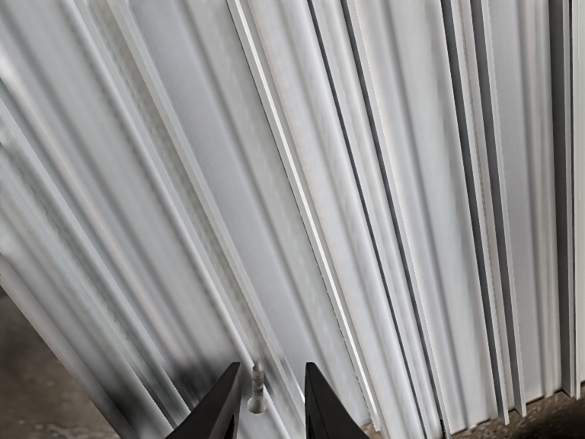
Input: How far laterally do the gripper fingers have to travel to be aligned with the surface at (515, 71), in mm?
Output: 77 millimeters right
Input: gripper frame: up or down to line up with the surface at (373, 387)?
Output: down
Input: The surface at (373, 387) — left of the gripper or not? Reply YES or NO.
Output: NO
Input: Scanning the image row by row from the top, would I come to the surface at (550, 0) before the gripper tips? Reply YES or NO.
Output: YES
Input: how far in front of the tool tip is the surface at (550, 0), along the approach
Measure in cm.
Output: roughly 1.7 centimeters
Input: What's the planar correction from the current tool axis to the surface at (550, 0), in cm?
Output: 8.4 centimeters right, then 11.9 centimeters up
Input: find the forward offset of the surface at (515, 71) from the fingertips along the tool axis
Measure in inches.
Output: roughly 0.7 inches
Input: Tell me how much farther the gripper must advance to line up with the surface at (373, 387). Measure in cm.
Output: roughly 0.9 centimeters
